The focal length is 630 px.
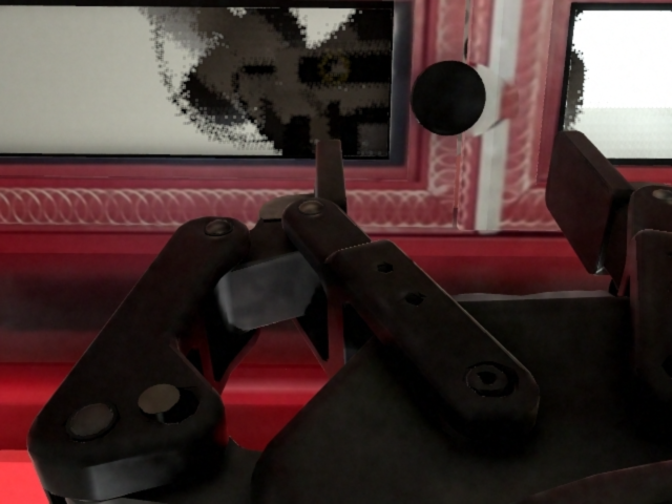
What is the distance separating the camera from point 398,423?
0.260 ft

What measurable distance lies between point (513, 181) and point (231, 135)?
0.394ft

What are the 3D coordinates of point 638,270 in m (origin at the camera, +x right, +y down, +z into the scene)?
(0.047, 0.003, 0.097)

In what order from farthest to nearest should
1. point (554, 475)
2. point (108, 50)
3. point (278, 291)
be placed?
point (108, 50) → point (278, 291) → point (554, 475)

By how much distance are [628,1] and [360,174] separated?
126mm

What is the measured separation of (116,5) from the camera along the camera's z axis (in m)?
0.25

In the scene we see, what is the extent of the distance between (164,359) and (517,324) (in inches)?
2.05

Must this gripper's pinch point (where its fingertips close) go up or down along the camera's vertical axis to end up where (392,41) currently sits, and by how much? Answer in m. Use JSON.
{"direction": "up", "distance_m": 0.060}

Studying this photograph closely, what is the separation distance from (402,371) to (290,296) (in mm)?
43

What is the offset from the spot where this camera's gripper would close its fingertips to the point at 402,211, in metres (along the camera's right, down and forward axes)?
(-0.001, 0.007, 0.094)

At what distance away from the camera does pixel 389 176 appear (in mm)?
263

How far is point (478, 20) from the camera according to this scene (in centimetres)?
24.7

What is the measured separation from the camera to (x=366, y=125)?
0.26 metres

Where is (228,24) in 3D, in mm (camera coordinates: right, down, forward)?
(-43, -91, 252)

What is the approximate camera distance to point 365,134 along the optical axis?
0.26 meters

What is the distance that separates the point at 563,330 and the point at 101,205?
219 millimetres

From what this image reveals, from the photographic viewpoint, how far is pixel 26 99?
0.855ft

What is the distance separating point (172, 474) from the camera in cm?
7.9

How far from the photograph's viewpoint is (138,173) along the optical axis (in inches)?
10.36

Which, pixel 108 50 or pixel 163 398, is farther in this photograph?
pixel 108 50

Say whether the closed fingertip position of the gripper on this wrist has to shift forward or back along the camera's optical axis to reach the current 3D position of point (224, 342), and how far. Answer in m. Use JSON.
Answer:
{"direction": "back", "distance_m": 0.047}

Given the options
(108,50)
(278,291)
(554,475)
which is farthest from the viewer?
(108,50)

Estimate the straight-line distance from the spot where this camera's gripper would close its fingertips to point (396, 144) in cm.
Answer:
9.0

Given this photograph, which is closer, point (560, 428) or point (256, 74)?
point (560, 428)

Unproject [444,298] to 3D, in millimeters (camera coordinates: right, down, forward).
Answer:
(16, 7, 91)

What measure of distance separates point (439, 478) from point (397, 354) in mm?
19

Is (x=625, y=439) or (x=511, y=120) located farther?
(x=511, y=120)
